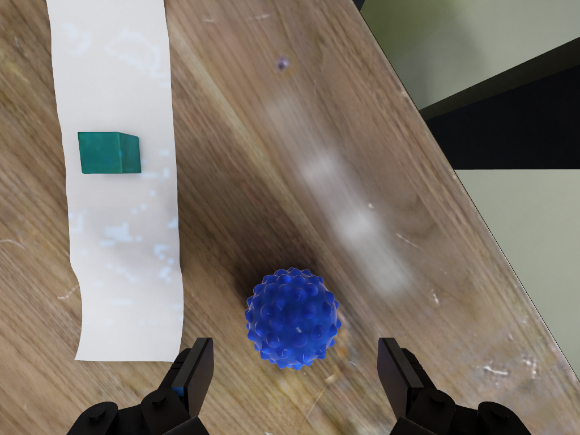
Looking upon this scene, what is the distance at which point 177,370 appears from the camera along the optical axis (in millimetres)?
129

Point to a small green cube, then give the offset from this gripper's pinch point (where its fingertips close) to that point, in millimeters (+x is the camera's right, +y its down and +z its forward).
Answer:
(103, 144), offset (-120, -115, 27)

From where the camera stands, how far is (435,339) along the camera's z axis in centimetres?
23.8

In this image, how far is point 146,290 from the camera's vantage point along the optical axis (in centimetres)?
22.7

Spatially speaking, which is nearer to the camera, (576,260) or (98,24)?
(98,24)

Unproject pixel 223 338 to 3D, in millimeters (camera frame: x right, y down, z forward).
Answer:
(-53, 97, 236)

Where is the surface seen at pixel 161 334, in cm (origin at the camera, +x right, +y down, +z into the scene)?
(-9.9, 9.0, 22.7)

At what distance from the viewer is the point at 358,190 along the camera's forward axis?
8.60 inches

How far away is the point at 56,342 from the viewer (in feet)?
0.773

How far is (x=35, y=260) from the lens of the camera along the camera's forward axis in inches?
8.84

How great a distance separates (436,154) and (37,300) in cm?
32.5

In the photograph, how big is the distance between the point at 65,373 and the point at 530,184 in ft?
4.568

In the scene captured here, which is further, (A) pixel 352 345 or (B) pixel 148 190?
(A) pixel 352 345

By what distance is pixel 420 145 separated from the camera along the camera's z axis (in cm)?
21.4

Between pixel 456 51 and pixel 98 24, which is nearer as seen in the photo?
pixel 98 24

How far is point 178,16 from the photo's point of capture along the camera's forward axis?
19.9cm

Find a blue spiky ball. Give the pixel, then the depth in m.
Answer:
(276, 325), 0.169 m

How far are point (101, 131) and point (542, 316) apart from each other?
1563 mm

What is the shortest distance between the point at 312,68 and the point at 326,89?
0.017 m
